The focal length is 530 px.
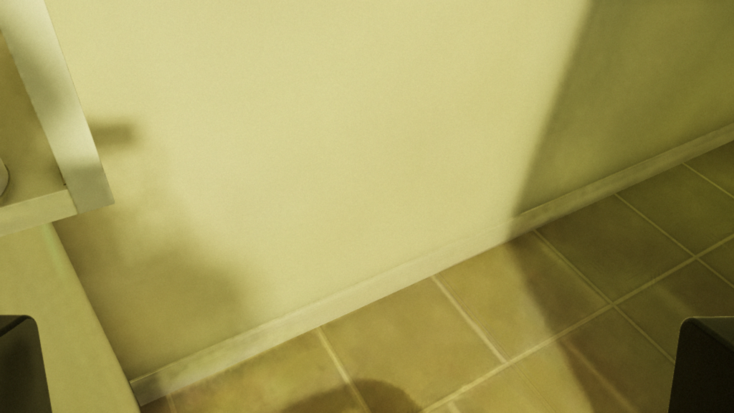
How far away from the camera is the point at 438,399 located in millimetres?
1014

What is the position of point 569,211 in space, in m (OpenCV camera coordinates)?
(0.536, 0.012, 1.404)

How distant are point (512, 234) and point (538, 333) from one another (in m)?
0.269

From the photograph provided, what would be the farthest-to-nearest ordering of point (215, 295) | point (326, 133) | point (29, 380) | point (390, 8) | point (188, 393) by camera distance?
point (188, 393) → point (215, 295) → point (326, 133) → point (390, 8) → point (29, 380)

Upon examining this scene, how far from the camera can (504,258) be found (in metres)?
1.284

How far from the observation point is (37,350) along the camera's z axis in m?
0.070

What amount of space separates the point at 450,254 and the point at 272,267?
45.2cm

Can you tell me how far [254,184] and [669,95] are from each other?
1078 mm

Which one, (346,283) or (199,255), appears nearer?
(199,255)

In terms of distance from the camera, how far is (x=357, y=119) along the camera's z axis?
81.3 centimetres

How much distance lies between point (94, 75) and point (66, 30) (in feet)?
0.179

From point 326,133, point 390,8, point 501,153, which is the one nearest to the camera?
point 390,8

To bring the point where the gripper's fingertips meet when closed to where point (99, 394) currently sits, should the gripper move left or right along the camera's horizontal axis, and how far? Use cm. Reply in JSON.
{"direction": "left", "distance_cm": 27.4}

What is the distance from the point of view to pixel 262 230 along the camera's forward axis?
33.84 inches

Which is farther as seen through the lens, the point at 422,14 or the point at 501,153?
the point at 501,153

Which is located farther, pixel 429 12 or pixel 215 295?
pixel 215 295

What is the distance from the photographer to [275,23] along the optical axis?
643mm

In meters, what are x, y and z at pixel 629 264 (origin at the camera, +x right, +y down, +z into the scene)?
(0.644, 0.142, 1.301)

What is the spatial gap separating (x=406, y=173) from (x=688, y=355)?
2.947 ft

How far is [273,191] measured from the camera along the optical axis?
818 millimetres

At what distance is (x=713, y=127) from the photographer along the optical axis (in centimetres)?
160.1

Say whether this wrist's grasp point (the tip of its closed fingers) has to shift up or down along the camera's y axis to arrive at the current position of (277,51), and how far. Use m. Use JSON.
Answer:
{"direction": "up", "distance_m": 0.216}

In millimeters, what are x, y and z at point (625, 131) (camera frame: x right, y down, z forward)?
(639, -185, 1310)

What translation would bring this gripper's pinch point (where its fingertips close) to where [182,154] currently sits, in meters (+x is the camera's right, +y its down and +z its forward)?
(-0.239, -0.088, 0.606)

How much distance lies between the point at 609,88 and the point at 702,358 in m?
1.211

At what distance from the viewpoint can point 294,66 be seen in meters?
0.695

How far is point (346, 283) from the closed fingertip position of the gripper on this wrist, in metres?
1.014
